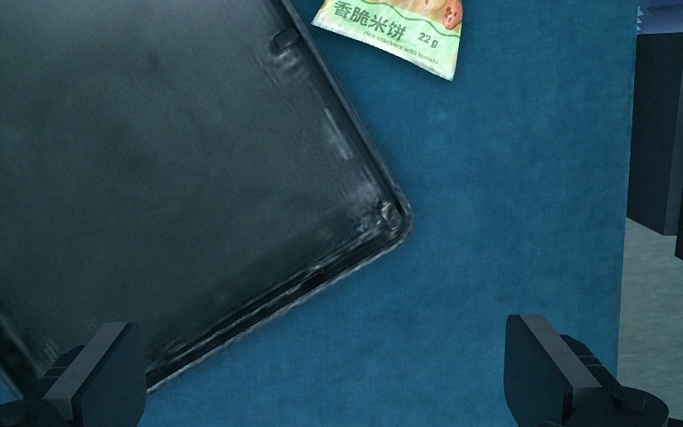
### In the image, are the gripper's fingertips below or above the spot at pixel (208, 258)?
below

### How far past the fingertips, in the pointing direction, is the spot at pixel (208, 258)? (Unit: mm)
290 mm

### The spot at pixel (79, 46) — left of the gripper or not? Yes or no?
yes

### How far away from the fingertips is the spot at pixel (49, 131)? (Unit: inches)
13 in

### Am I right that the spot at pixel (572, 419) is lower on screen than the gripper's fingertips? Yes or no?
yes

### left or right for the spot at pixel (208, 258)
left

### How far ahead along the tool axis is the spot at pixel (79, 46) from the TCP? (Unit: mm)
286 mm

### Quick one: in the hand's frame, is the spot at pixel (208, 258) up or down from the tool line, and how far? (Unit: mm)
down 67 mm

